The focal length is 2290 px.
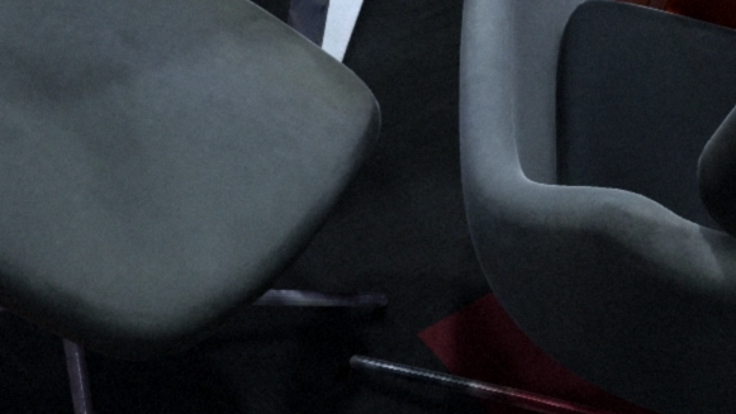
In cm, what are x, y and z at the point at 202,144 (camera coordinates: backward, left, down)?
(-231.7, 16.8, -6.3)

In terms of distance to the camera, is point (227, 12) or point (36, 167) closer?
point (36, 167)

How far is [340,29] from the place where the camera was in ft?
9.89

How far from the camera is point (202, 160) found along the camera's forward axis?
2303 mm

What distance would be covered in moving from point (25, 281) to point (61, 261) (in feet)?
0.13

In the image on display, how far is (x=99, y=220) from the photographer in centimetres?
220.9

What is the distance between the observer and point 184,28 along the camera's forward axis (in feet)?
7.95

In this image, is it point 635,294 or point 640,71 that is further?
point 640,71

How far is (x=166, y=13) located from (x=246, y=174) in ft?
0.77

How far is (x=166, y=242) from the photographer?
2.21 m

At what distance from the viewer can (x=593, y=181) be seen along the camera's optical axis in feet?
7.71

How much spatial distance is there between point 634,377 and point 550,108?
0.39m

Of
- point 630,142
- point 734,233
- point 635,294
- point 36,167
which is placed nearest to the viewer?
point 734,233

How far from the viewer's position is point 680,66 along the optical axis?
8.161 feet

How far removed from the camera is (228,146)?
7.628 feet

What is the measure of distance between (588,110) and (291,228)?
35.2 cm

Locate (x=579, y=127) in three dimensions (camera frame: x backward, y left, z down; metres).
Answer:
(-2.382, -0.221, -0.083)
